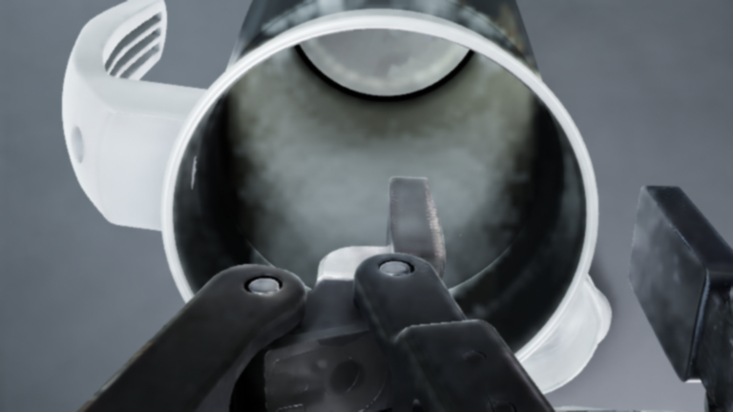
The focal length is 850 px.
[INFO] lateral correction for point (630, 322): Right
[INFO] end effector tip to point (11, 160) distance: 31.0cm
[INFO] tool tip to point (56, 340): 34.5cm
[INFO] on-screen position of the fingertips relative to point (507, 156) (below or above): Below
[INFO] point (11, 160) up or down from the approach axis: Down
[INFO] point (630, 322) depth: 43.4cm
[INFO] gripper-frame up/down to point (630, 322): 15.9cm down
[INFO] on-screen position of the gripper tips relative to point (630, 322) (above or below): Above
